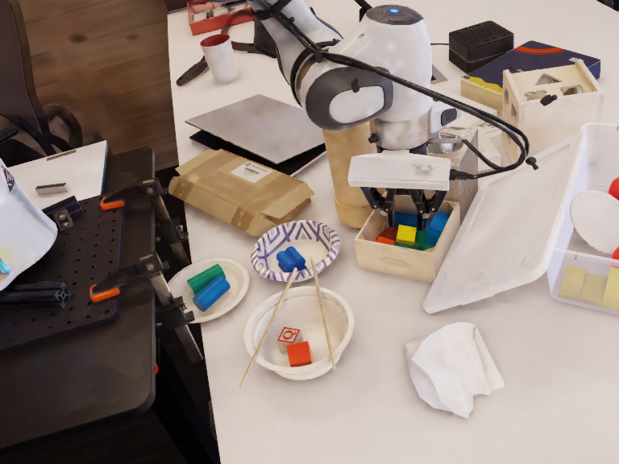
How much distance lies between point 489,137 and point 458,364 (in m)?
0.585

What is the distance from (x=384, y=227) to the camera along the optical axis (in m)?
1.022

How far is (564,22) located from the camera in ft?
5.008

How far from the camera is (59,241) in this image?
90.5cm

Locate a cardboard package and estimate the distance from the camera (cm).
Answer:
(258, 192), 110.2 cm

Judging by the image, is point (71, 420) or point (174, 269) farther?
point (174, 269)

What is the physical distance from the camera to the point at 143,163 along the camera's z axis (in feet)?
3.491

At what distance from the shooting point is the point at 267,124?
1318 mm

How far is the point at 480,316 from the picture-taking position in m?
0.841

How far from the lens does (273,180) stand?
112.7 centimetres

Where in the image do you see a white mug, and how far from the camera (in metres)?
(221, 65), 1.596 metres

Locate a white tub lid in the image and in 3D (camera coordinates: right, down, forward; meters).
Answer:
(508, 246), at (0.279, 0.020, 0.819)

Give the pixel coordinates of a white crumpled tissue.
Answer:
(430, 359)

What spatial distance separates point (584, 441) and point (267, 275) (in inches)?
19.54

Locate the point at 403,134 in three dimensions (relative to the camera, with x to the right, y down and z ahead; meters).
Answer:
(0.125, -0.130, 0.779)

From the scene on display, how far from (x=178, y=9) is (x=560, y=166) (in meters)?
1.763

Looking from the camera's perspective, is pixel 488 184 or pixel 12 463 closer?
pixel 488 184

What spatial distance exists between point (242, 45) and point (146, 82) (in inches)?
37.26

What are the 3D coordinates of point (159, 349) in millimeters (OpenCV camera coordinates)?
(-272, 212, 1056)

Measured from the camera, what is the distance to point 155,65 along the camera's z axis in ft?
8.316

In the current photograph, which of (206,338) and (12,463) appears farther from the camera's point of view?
(12,463)
